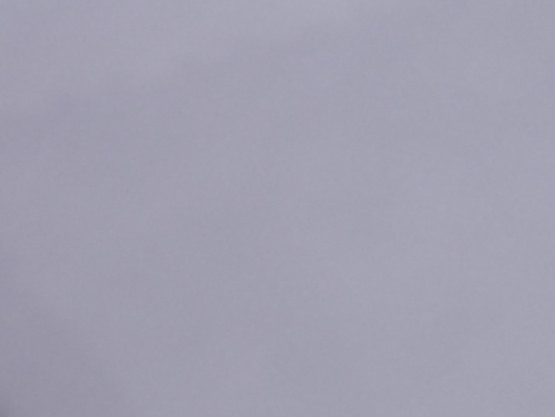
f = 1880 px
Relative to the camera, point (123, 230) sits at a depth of 215 millimetres.
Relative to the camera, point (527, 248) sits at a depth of 212 millimetres.
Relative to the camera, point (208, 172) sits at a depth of 215 millimetres.
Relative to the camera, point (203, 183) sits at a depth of 215 millimetres.
